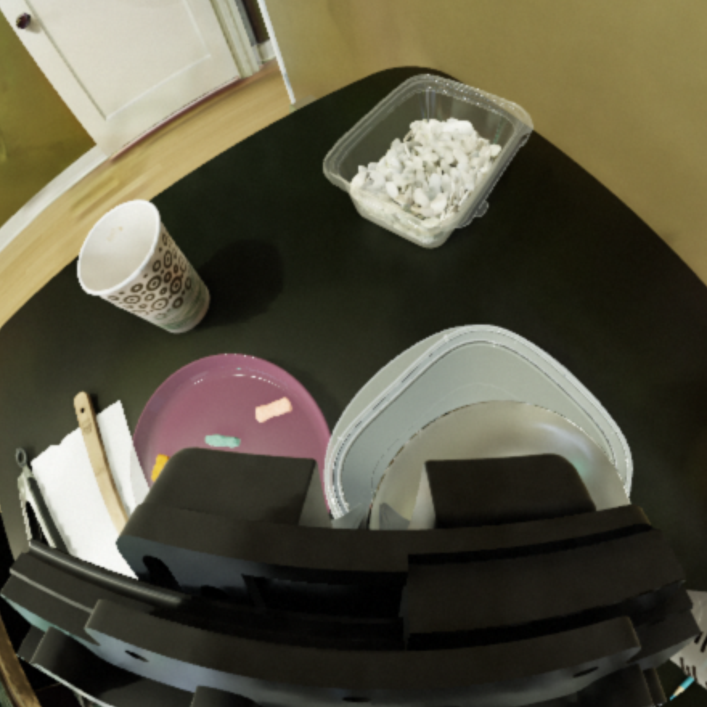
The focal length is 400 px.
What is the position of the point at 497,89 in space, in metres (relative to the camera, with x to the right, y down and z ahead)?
(0.177, -0.321, 0.391)

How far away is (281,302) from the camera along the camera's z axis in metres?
0.357

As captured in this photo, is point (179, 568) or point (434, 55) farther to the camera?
point (434, 55)

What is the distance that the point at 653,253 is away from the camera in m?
0.311

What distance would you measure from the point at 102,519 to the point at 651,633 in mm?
418

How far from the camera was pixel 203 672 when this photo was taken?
25 millimetres

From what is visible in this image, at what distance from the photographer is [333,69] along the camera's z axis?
0.735m

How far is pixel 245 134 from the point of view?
1514 millimetres

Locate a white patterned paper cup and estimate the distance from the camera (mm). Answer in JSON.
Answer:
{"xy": [130, 262], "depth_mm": 328}

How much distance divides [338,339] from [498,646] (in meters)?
0.315

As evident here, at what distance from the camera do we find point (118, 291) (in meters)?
0.261

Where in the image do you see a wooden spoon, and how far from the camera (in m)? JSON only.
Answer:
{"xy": [92, 447], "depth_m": 0.328}

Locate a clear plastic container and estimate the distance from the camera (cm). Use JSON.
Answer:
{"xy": [396, 110], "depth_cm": 34.7}

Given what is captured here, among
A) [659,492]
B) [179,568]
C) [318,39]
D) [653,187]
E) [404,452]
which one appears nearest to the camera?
[179,568]

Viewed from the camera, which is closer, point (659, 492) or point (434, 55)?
point (659, 492)

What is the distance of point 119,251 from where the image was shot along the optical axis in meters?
0.312

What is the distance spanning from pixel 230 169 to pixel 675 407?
1.756 feet

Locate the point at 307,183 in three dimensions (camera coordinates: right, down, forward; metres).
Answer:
(-0.051, -0.182, 0.401)

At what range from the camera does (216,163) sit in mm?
440

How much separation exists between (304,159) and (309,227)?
102mm
